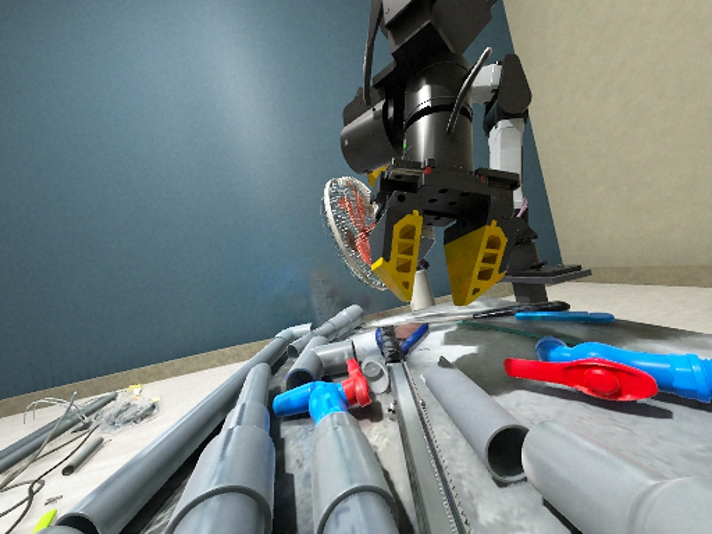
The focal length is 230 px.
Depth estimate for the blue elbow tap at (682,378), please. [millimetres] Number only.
122

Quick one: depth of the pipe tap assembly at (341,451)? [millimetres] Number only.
104

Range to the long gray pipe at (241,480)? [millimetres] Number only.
96

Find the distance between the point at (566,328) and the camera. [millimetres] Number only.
248

